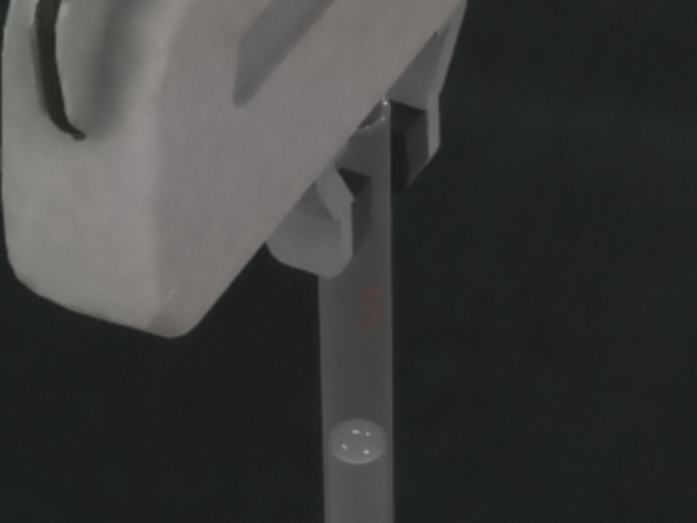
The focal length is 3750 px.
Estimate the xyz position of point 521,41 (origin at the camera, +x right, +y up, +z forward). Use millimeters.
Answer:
(55, 69, 1180)

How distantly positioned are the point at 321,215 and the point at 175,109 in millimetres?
107

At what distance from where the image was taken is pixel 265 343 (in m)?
1.084

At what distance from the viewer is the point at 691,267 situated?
1.099m

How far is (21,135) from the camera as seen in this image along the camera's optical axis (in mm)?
670

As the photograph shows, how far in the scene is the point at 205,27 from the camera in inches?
25.82

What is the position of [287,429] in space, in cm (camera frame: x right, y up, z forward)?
(-1.7, -4.7, 105.8)

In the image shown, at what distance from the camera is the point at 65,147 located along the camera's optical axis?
0.666 meters

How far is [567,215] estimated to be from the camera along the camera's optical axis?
1.118m

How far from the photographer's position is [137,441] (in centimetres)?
105.7

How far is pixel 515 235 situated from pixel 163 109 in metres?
0.467

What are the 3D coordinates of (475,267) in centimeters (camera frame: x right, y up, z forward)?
(3.7, -0.2, 110.4)

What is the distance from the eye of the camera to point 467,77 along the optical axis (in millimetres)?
1168

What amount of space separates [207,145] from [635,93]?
50.2cm

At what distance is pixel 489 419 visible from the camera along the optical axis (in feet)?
3.467
